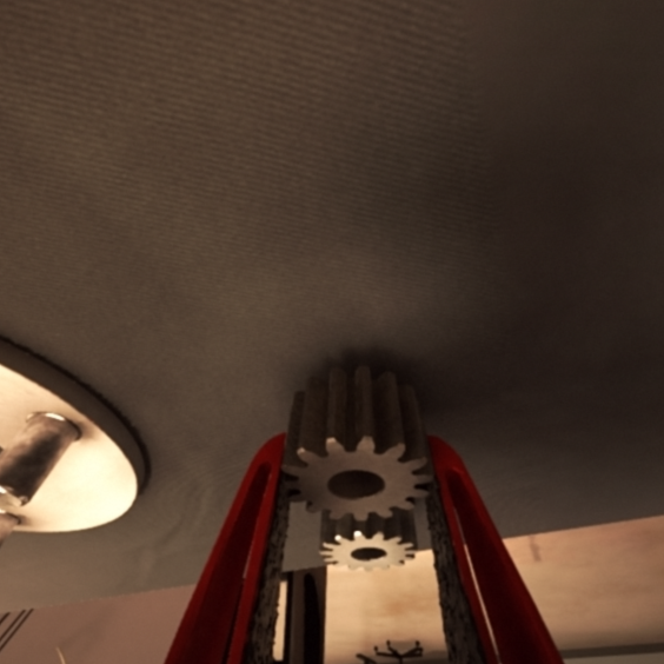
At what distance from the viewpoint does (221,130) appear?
0.07 metres

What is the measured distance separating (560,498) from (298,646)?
1.462 ft

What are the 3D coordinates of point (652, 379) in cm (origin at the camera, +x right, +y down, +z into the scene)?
(10.8, 1.6, 11.2)

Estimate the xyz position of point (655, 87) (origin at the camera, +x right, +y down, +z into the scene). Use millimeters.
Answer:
(62, -47, 66)

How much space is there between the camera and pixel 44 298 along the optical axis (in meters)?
0.10

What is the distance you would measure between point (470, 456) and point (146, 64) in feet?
0.52

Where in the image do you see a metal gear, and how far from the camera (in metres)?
[366,445], 0.082 metres

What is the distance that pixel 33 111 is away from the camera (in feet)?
0.24

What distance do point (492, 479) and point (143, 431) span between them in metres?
0.15

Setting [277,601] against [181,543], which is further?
[181,543]

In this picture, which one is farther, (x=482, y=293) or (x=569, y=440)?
(x=569, y=440)

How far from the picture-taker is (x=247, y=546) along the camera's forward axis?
0.09 metres

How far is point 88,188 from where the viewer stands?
0.08 m

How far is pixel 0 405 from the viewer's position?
119 millimetres

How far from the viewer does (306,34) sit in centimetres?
6.4

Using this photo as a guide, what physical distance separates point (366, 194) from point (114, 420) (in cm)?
12.0

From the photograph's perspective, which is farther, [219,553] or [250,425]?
[250,425]

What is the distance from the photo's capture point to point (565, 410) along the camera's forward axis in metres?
0.12
